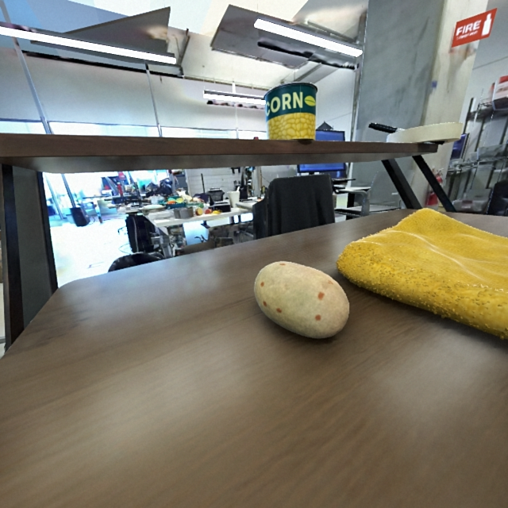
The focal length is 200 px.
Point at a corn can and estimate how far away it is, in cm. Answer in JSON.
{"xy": [297, 116], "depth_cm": 23.4}
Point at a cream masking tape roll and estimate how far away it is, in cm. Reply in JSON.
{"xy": [427, 136], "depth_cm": 34.6}
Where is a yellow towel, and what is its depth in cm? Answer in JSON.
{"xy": [412, 258], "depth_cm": 14.5}
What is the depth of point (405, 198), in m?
0.47
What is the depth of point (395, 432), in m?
0.07
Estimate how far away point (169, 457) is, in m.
0.07
